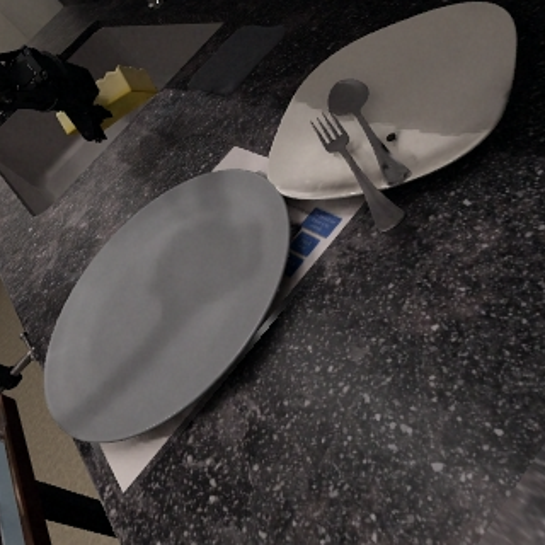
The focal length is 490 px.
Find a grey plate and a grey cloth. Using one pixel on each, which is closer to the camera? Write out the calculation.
Grey plate: at (206, 300), depth ≈ 40.0 cm
Grey cloth: at (218, 74), depth ≈ 66.5 cm
Compare the depths: 40.0 < 66.5
Closer: grey plate
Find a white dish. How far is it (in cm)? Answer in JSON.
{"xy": [472, 60], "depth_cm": 39.6}
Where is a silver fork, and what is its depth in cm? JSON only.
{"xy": [380, 208], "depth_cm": 33.1}
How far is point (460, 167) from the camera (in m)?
0.349
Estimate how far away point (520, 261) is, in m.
0.285
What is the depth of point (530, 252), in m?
0.285
